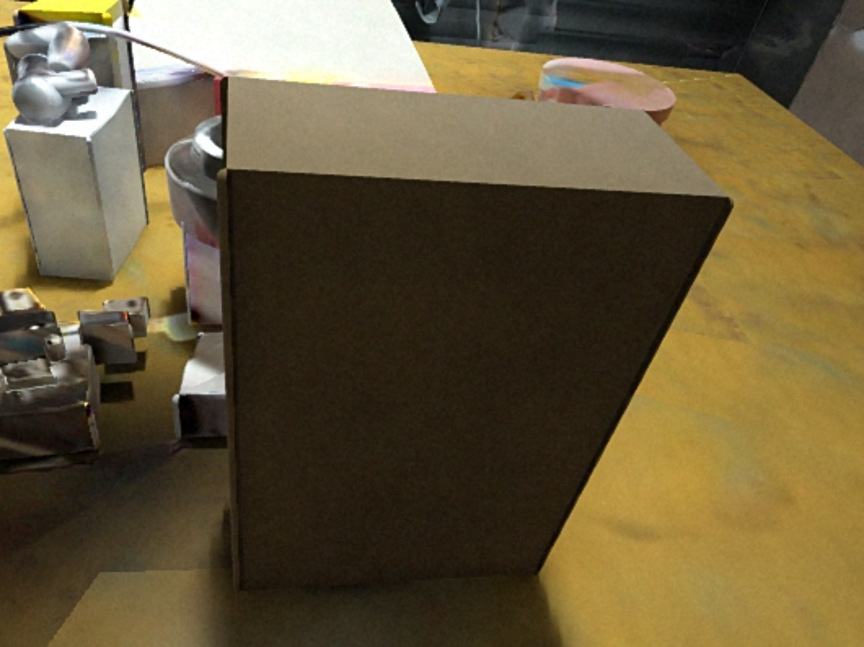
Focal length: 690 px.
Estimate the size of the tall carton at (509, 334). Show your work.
Actual span ≈ 11.0 cm
Edge pixels: (223, 334), (666, 334)
Span in the image = 666 − 223 = 443 px
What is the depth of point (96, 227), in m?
0.324
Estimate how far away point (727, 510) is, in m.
0.292
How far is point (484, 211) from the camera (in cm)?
14.4
